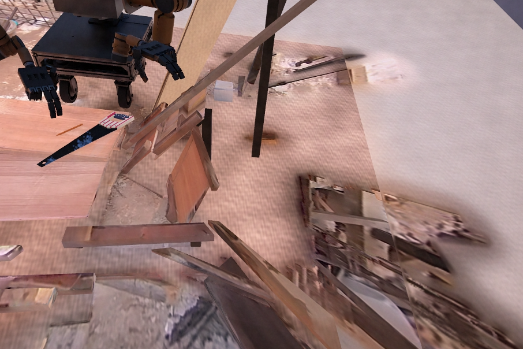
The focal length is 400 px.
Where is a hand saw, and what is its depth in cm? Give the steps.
Pixel: (108, 128)
Edges: (38, 165), (125, 115)
Apparent span = √((125 - 38)² + (165 - 115)²) = 100 px
Real span ≈ 52.6 cm
Distance = focal length × real span / apparent span = 400 × 52.6 / 100 = 210.4 cm
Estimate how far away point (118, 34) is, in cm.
202.4
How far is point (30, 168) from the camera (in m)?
1.965
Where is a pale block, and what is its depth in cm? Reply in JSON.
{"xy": [226, 87], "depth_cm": 280.8}
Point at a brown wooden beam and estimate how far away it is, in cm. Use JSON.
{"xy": [160, 234], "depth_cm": 186.5}
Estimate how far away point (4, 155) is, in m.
2.015
